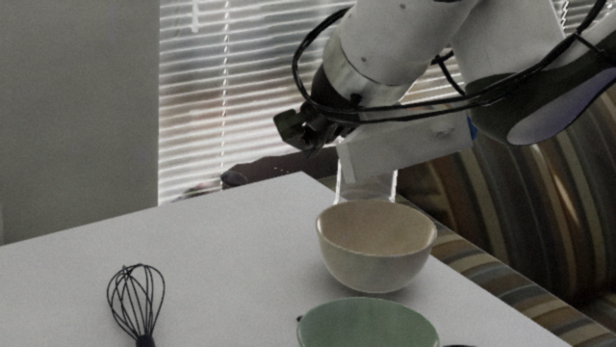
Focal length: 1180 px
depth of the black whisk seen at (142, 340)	4 ft.
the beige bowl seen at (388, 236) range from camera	5 ft.
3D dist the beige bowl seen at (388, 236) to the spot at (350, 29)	2 ft.
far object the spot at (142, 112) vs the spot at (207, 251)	The spot at (142, 112).
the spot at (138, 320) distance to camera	4 ft.
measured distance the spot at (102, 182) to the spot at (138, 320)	2 ft.
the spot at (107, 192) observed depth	7 ft.
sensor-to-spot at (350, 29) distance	3 ft.
